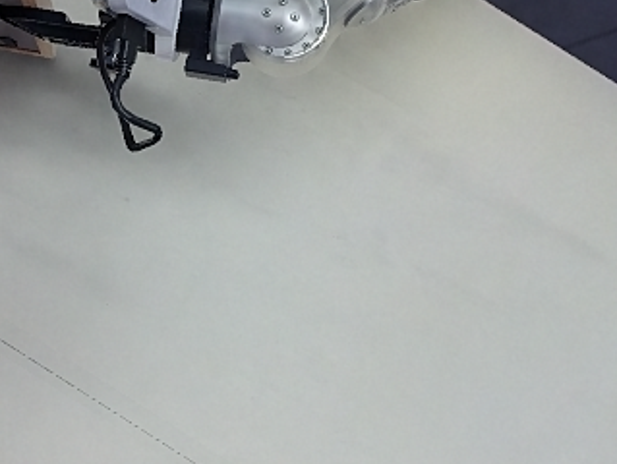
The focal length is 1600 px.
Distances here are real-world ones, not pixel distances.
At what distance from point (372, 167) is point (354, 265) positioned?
7.4 centimetres

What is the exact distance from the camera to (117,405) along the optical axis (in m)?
1.10

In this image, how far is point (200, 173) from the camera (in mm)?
1138

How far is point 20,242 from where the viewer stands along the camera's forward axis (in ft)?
3.63

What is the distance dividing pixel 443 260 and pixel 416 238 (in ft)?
0.08

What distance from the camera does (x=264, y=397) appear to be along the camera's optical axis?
1118 millimetres

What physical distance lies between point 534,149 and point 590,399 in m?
0.18

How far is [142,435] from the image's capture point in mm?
1099

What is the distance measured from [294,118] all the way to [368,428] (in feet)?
0.75

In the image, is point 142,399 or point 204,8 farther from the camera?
point 142,399

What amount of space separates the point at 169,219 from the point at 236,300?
75 mm

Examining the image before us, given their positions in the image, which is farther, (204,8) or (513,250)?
(513,250)

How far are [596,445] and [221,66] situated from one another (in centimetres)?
40.2

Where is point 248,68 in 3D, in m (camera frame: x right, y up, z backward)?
(-0.043, 0.118, -1.158)

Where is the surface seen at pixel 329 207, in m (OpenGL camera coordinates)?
(0.015, 0.017, -1.150)

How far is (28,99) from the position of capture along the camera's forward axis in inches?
44.33

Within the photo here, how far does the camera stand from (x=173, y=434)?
1.10 meters

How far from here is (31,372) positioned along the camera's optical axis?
43.04 inches

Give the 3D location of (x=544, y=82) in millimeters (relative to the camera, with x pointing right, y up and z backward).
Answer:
(174, 111, -1195)

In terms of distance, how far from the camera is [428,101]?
1.18 metres
